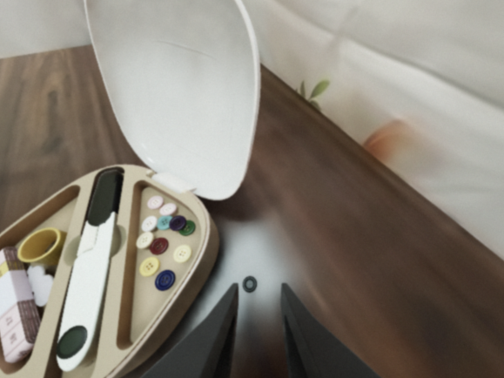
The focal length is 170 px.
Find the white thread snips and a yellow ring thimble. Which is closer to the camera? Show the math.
White thread snips: at (86, 342), depth ≈ 7.8 cm
Yellow ring thimble: at (33, 249), depth ≈ 10.1 cm
Depths: 7.8 < 10.1
Answer: white thread snips
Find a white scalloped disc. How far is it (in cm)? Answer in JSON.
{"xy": [39, 281], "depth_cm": 9.4}
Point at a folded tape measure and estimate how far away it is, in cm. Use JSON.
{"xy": [3, 275], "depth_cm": 9.2}
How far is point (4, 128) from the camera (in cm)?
20.9
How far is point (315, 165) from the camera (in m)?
0.194
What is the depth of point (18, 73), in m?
0.274
